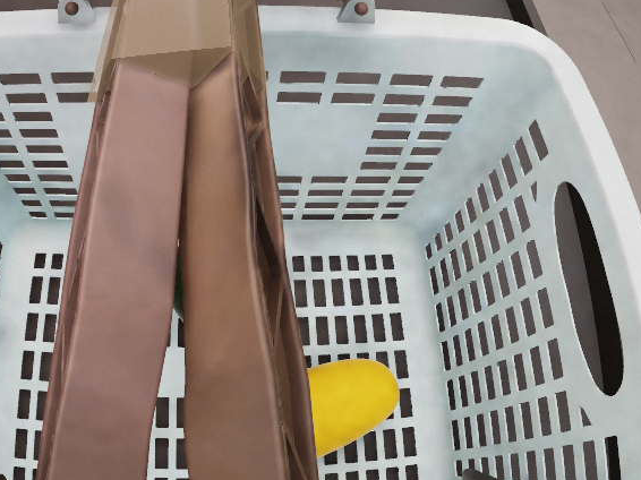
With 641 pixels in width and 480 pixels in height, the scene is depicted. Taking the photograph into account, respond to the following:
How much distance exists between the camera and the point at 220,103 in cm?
7.6

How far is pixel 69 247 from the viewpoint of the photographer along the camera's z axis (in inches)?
2.70

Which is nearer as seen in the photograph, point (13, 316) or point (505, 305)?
point (505, 305)

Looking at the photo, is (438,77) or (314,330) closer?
(438,77)

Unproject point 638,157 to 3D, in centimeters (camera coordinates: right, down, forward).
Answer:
(109.0, -24.4, 161.7)

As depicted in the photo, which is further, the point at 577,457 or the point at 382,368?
the point at 382,368

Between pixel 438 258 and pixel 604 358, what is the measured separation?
17.9cm

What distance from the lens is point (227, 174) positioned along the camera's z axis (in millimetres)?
72

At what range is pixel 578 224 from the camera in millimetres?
466

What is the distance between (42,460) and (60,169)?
11.87 inches

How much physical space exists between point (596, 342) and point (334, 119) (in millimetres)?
303

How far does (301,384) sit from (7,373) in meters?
0.346

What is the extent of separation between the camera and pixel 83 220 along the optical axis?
71 mm

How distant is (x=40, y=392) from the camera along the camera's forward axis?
0.336 m

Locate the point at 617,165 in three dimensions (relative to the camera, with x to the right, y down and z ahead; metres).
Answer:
(0.153, -0.033, 0.247)

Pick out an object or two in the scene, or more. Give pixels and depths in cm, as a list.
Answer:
- light blue basket [172, 23]: 7.7 cm

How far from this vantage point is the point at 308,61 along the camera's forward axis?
0.268 meters

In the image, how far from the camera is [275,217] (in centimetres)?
7.8
